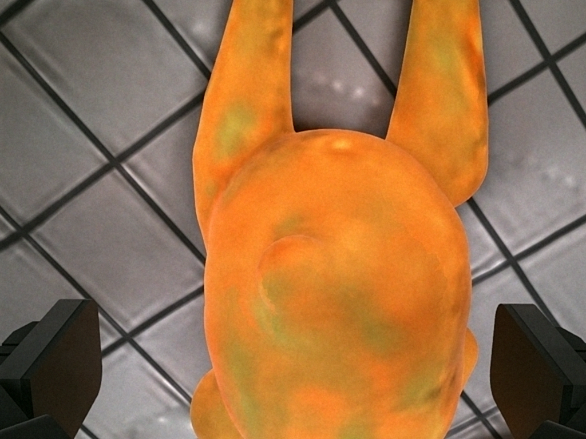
Tell me the distance between the camera and point (430, 82). [cm] Number only. Answer: 16.6
Tell me the distance between the camera and point (141, 21). [cm] Number only. Answer: 18.1
Tell me the distance between the camera and point (298, 35). [cm] Number only. Answer: 18.2
